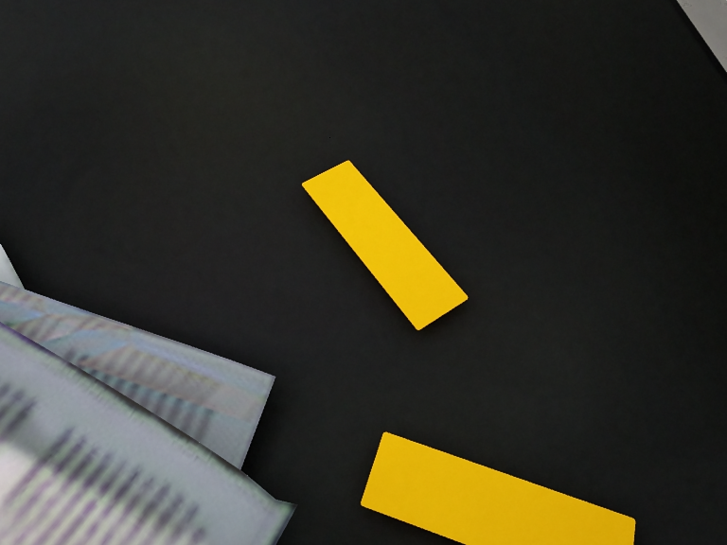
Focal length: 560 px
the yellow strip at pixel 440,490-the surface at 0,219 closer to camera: the yellow strip at pixel 440,490
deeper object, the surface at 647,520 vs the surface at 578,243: the surface at 578,243
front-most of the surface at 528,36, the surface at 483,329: the surface at 483,329
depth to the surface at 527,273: 140 millimetres
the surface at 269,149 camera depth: 159 millimetres
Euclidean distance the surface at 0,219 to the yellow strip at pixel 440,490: 128 millimetres
